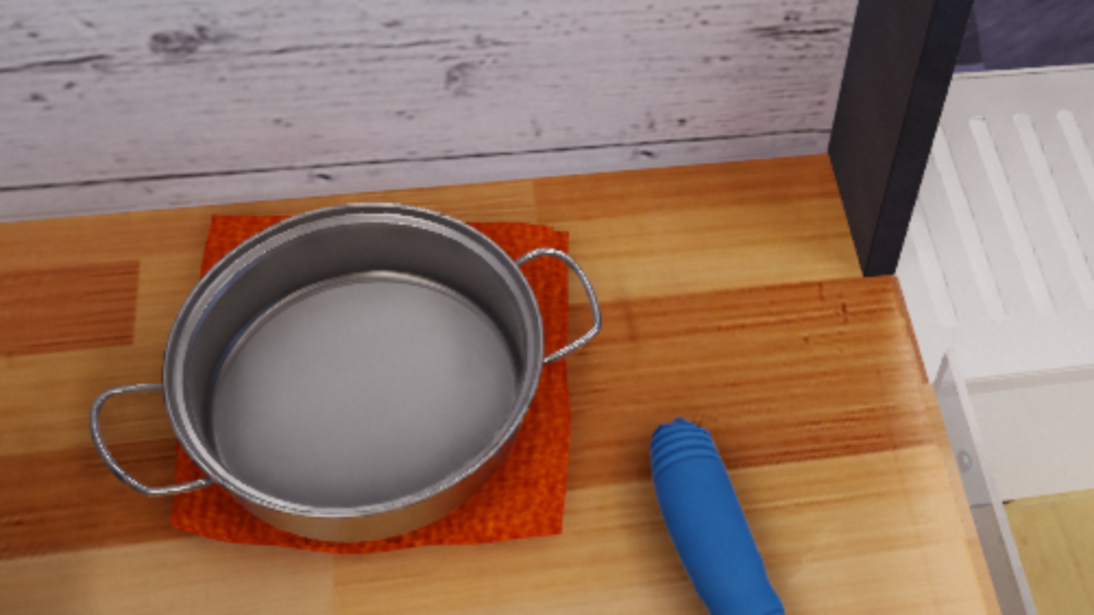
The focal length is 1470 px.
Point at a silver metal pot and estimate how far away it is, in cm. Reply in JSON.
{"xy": [345, 367], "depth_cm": 44.7}
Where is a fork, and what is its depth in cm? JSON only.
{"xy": [728, 561], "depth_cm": 40.8}
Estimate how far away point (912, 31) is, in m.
0.421
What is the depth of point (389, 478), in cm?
42.6
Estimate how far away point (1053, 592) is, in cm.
54.1
